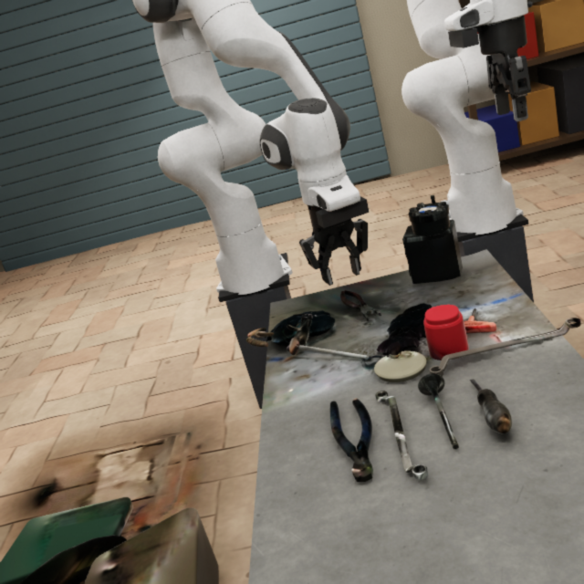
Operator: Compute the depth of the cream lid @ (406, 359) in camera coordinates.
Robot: about 110 cm
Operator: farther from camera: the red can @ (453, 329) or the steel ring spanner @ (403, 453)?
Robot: the red can
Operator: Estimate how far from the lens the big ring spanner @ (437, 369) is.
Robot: about 106 cm
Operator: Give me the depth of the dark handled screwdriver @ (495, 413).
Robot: about 87 cm
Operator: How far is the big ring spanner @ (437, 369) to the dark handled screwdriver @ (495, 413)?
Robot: about 20 cm
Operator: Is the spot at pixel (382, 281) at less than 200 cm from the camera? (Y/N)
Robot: Y
